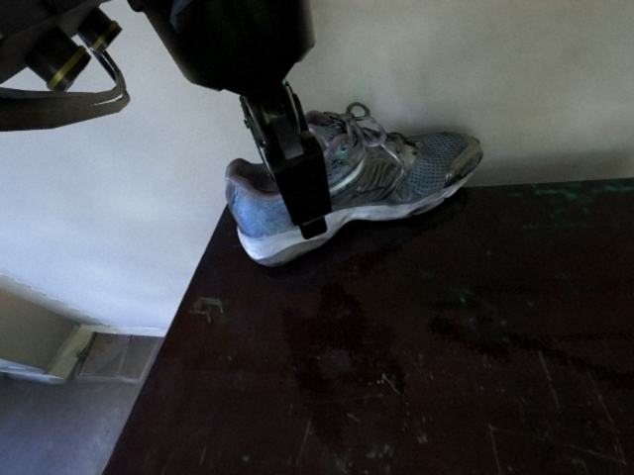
Point (477,424) sits 174 mm from the camera.
Between point (442,419) and point (109,400), the object deeper in the scene is point (109,400).
From the viewpoint of this photo, point (239,301) is 268 mm away.
The estimated distance from point (477,424) to point (239,301) is 212 mm.
